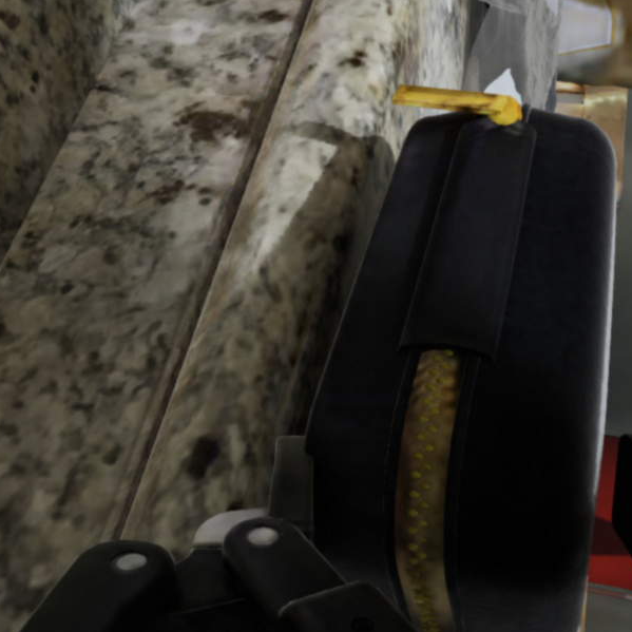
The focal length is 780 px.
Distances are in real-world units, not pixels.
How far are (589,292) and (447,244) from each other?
3.1 cm

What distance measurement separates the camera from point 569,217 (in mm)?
172

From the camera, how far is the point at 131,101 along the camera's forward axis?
0.29m

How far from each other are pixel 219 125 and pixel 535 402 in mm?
170

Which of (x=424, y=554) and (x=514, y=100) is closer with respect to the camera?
(x=424, y=554)

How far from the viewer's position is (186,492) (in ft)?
0.62

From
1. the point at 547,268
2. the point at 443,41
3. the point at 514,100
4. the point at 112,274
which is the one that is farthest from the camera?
the point at 443,41

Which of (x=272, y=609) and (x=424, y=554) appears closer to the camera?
(x=272, y=609)

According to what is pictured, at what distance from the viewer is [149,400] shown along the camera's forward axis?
21.9 cm

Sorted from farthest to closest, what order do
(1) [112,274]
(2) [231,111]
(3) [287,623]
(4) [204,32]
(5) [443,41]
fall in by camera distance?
(5) [443,41], (4) [204,32], (2) [231,111], (1) [112,274], (3) [287,623]

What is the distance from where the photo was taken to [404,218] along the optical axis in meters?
0.18

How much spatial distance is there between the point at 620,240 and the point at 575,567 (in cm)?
185.4

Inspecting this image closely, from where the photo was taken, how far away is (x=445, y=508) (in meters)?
0.13

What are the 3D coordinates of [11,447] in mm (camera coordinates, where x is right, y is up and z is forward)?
(-85, -37, 223)

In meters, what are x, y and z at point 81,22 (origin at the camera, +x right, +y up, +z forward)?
(-0.086, 0.107, 0.289)

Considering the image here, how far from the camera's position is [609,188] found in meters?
0.18

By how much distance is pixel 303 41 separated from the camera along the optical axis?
0.27 meters

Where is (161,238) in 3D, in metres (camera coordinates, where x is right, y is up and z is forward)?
(-0.049, 0.024, 0.249)

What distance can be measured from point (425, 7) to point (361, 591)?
25.8 centimetres

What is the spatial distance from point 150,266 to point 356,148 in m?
0.07

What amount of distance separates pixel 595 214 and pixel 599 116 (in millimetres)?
913

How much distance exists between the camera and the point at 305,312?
0.21 metres
